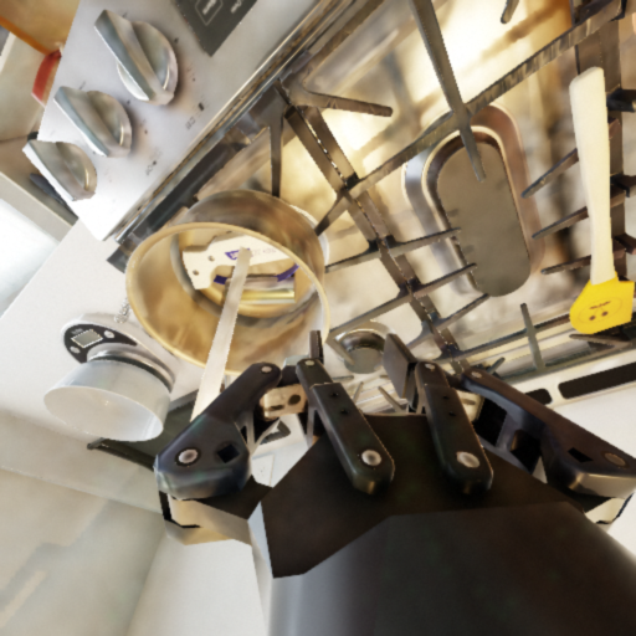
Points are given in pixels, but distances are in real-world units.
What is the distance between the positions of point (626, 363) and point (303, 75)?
21.84 inches

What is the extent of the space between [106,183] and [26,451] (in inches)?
31.51

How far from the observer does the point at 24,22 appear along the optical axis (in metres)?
0.645

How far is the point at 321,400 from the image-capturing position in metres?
0.093

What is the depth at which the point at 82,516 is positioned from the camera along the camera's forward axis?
0.746 metres

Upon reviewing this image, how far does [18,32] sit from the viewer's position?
65.4 centimetres

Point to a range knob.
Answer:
[51, 162]

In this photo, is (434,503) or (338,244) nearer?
(434,503)

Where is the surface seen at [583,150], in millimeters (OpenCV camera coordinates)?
(223, -140, 236)

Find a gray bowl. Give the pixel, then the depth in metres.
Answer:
(109, 399), 0.540 metres

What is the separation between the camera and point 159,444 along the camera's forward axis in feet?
2.440

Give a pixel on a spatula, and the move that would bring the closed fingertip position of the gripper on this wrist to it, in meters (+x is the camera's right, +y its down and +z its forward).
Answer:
[604, 299], offset (0.325, -0.039, 0.165)

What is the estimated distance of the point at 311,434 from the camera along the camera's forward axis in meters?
0.105

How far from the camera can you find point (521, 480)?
0.254ft

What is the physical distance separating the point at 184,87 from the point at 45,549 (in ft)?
3.341

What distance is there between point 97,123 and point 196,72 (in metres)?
0.100

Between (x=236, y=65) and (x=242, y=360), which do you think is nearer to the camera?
(x=236, y=65)

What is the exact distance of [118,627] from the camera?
0.714 m

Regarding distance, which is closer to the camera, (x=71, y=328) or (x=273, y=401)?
(x=273, y=401)

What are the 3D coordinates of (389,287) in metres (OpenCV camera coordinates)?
(0.112, -0.048, 0.439)
